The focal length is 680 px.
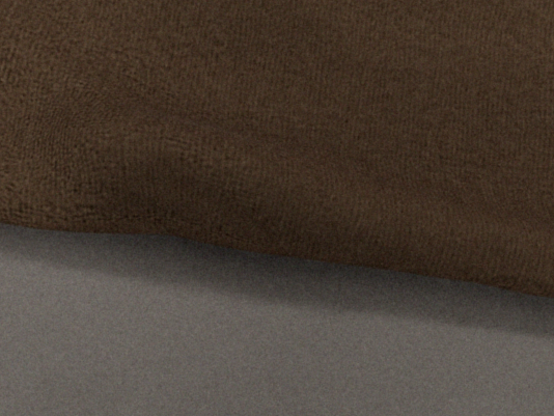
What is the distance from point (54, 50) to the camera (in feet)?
0.906

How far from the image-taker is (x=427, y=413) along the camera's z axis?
0.264 m

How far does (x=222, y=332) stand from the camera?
0.263 meters

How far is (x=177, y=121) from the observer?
0.253m

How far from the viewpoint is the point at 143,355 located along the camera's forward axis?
0.839 feet

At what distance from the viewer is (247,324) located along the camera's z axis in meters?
0.265

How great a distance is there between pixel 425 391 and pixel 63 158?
165 millimetres

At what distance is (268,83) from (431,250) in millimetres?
96

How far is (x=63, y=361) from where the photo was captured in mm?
251

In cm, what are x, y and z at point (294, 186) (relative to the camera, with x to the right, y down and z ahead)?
(0.6, -0.7, 24.8)

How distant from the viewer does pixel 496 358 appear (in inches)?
10.80

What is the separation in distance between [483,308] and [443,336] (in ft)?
0.069

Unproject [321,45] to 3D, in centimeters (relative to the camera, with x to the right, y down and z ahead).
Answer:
(1.8, -6.7, 29.4)

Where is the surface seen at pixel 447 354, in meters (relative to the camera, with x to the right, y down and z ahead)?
(0.068, 0.059, 0.272)

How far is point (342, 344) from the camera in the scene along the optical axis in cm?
26.8
